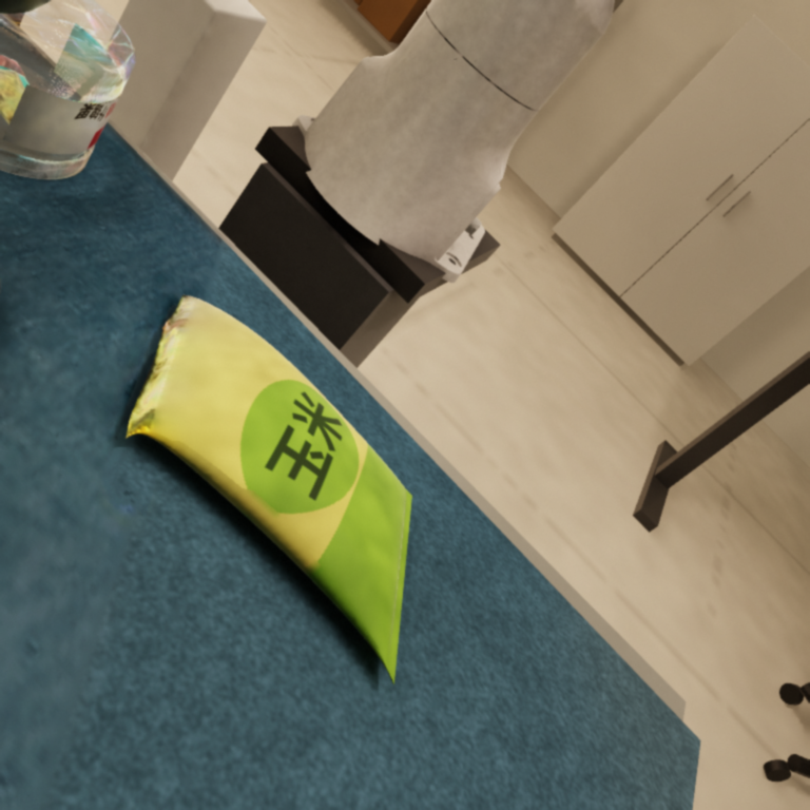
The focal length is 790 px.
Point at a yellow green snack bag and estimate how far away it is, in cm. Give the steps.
Location: (259, 436)
Opposite edges: (156, 352), (403, 579)
Apparent size = √((403 - 156)² + (579 - 352)²) = 335 px
Actual size ≈ 15.6 cm
Distance from the camera = focal length · actual size / apparent size = 790 · 15.6 / 335 = 36.8 cm
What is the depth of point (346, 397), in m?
0.47
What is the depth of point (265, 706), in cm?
30.0
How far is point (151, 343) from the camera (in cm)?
39.3
